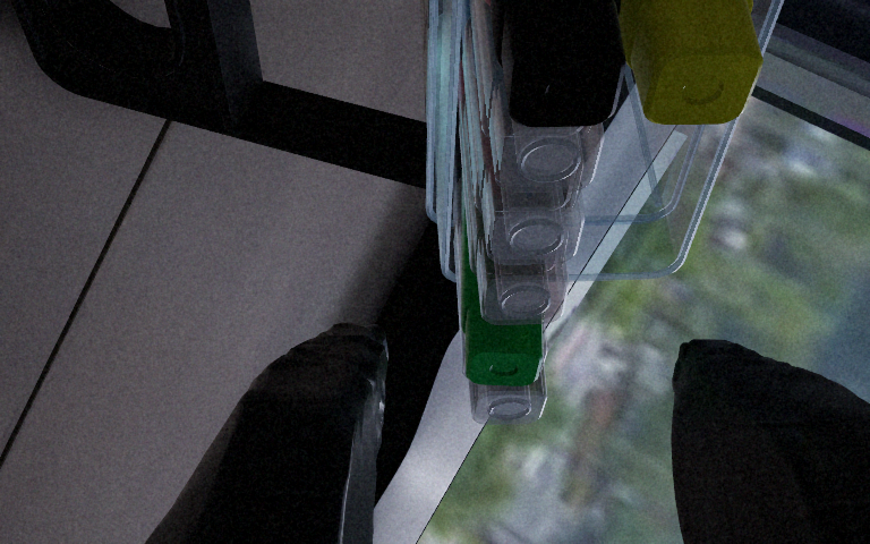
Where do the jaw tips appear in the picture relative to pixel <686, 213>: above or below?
Below
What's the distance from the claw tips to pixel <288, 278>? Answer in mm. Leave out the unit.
200
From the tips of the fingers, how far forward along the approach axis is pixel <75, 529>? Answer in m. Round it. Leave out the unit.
0.11
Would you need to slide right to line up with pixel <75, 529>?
No
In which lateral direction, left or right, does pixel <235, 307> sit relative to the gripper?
left
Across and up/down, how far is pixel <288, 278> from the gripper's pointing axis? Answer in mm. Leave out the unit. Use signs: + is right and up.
-54, -91
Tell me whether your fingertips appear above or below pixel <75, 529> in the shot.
Above
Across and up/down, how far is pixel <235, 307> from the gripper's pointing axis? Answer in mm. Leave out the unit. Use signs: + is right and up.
-66, -89
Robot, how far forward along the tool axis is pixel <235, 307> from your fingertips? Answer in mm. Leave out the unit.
151
